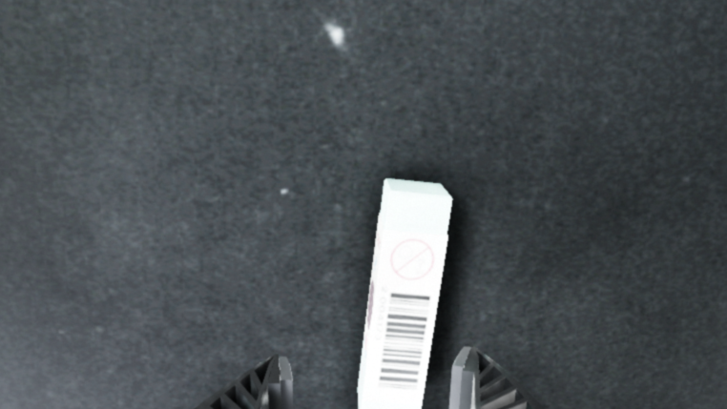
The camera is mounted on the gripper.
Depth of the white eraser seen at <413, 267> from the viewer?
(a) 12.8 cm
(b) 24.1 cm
a
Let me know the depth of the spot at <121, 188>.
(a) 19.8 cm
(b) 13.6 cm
b
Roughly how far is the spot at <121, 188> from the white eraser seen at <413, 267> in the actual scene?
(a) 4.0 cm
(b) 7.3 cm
b
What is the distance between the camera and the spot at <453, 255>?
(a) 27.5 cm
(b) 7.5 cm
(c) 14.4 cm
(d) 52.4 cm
c
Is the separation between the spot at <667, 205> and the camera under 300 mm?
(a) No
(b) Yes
b
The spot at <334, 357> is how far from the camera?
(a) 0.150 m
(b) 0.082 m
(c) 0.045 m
a
